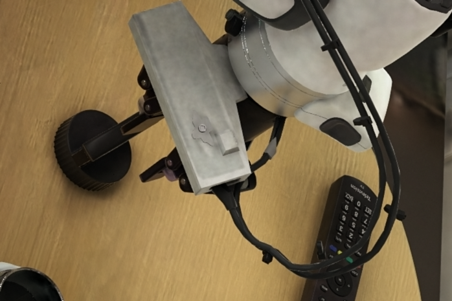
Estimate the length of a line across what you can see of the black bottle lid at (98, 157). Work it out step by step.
True span: about 7.0 cm
Edge pixels: (97, 191), (100, 111)
Span in pixels = sqrt((100 - 97)^2 + (191 - 111)^2) = 80 px
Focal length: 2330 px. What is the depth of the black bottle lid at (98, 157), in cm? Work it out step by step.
Distance from the camera = focal length * true span / span in pixels = 2330 * 7.0 / 80 = 203.9 cm
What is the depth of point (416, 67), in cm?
277.4
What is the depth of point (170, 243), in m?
2.052
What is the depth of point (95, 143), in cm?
195.3
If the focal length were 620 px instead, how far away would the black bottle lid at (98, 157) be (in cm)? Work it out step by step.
Distance from the camera = focal length * true span / span in pixels = 620 * 7.0 / 80 = 54.2 cm
